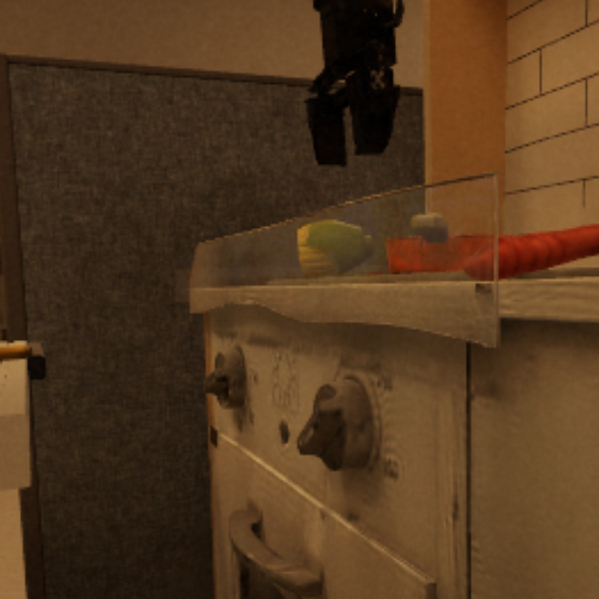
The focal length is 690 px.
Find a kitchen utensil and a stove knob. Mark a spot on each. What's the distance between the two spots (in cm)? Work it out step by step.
Kitchen utensil: at (540, 252), depth ≈ 23.0 cm
Stove knob: at (337, 405), depth ≈ 29.3 cm
Difference across the image ≈ 8.4 cm
Depth difference = 29.3 - 23.0 = 6.3 cm
Total distance = √(difference across the image² + depth difference²) = √(8.4² + 6.3²) = 10.5 cm
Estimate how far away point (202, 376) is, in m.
0.722
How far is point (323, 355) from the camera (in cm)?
34.0
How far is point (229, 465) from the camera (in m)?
0.499
